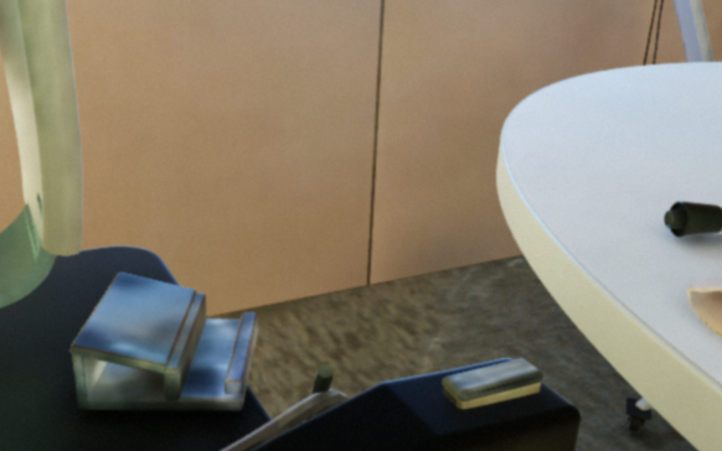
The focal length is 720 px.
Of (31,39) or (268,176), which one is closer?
(31,39)

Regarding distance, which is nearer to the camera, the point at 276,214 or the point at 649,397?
the point at 649,397

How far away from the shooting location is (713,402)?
9.87 inches

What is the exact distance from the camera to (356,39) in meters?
1.62

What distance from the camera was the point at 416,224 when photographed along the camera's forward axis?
1.88 meters

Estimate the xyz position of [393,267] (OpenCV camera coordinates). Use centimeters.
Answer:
(8.7, 11.0, 189.9)

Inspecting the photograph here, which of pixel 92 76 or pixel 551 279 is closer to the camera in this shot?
pixel 551 279

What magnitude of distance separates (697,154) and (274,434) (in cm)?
48.8

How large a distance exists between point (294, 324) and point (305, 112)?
491 mm

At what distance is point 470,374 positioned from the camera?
12.5 centimetres

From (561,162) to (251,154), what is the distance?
1.17m

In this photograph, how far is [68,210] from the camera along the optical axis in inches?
4.67

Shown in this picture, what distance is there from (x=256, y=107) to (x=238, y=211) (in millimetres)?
240

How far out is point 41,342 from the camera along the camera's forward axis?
0.729 ft

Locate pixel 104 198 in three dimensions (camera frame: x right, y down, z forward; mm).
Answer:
(-522, -55, 1495)

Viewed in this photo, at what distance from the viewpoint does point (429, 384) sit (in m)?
0.13

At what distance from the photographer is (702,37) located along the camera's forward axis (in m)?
1.08
